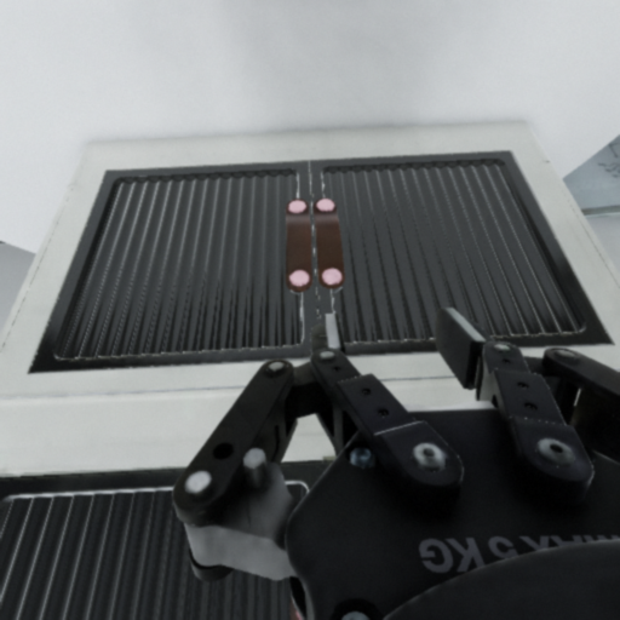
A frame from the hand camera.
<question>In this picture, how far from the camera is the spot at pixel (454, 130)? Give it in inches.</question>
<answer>Maybe 13.4 in.</answer>
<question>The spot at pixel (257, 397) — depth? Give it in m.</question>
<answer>About 0.100 m.</answer>
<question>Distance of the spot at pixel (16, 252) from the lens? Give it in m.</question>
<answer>The camera is 0.688 m from the spot at pixel (16, 252).</answer>
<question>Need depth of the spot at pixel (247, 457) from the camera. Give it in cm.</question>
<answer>Its depth is about 7.9 cm.</answer>
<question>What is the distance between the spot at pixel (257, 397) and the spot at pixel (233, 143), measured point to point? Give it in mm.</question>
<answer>Estimated: 314 mm.</answer>
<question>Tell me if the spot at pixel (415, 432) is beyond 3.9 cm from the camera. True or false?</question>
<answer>True</answer>
